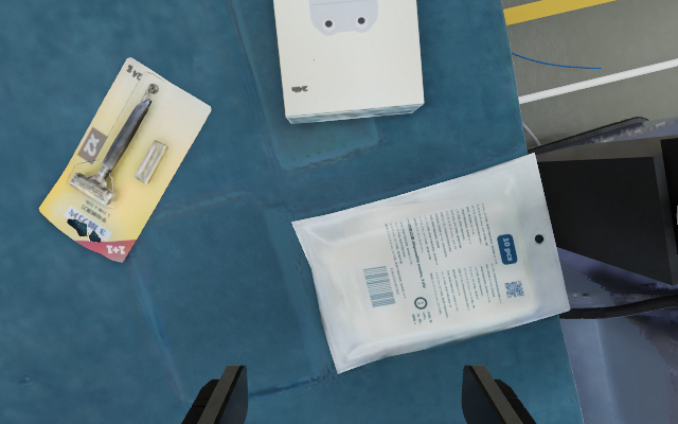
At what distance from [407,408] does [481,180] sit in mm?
255

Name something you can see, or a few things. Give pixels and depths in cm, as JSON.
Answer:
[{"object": "white plastic packet", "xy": [381, 269], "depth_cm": 37.6}, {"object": "razor blister pack", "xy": [109, 197], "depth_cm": 35.4}]

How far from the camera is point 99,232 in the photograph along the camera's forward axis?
370 mm

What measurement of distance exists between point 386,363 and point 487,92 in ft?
0.97

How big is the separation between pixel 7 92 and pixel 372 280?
0.40m

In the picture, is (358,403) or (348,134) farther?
(358,403)

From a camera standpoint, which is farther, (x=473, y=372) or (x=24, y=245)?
(x=24, y=245)

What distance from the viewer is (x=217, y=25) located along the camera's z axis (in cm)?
35.5

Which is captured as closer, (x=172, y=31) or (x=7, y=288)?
(x=172, y=31)

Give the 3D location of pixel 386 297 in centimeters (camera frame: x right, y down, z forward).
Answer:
(4.8, 8.7, 37.9)

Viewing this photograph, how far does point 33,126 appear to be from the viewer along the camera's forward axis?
1.186 feet

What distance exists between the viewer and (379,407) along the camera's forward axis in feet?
1.32

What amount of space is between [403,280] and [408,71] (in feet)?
0.65

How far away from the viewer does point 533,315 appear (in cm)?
38.9

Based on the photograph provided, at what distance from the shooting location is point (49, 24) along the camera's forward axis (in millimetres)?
352

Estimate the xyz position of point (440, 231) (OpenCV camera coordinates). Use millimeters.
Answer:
(102, 20, 374)

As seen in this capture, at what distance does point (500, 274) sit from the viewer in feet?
1.24

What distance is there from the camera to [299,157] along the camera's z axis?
1.216 feet
